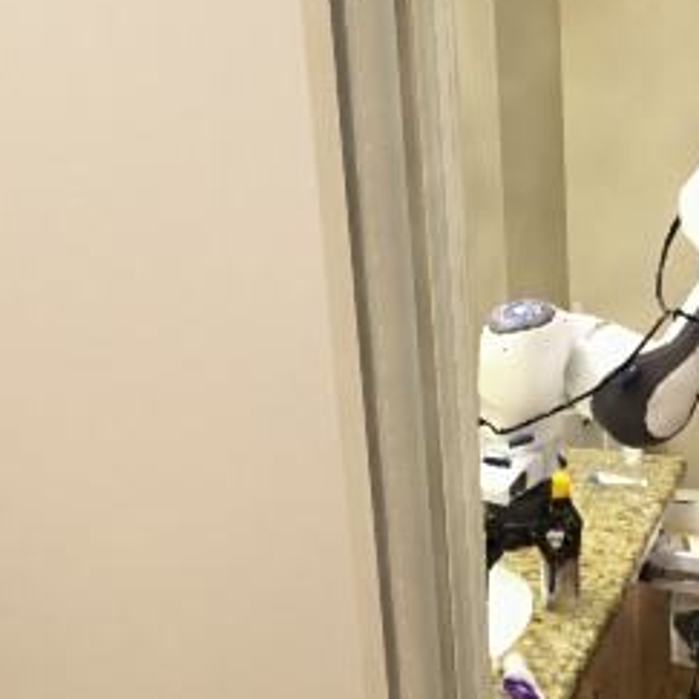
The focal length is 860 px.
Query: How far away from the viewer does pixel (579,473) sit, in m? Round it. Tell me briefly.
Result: 1.70 m or so.
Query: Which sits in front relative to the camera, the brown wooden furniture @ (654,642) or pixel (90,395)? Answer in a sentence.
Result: Pixel (90,395) is closer to the camera.
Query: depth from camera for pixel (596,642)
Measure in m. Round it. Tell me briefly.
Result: 1.13 m from the camera.
